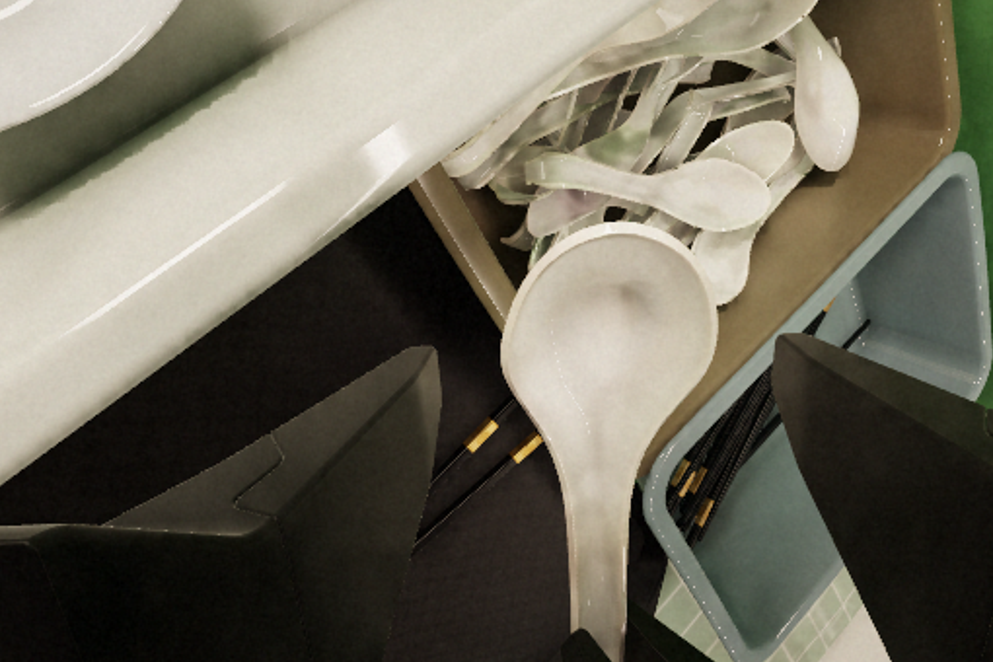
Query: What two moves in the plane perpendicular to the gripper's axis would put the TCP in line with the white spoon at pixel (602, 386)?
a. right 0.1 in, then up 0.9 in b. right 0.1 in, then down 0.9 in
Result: b
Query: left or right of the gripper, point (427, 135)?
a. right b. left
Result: b
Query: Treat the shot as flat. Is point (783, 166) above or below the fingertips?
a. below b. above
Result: b
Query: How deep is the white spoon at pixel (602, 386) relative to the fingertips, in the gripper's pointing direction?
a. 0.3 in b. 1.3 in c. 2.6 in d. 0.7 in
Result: b
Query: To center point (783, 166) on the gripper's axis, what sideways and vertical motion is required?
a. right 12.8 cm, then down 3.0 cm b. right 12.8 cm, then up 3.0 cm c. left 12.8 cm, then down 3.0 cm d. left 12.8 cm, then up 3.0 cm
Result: a
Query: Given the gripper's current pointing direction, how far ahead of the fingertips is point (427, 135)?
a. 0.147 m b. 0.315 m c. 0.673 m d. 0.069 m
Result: d
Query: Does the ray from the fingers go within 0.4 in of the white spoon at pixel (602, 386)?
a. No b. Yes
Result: a
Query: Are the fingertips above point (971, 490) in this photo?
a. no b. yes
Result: b
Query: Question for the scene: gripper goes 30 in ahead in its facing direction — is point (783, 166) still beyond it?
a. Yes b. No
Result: b
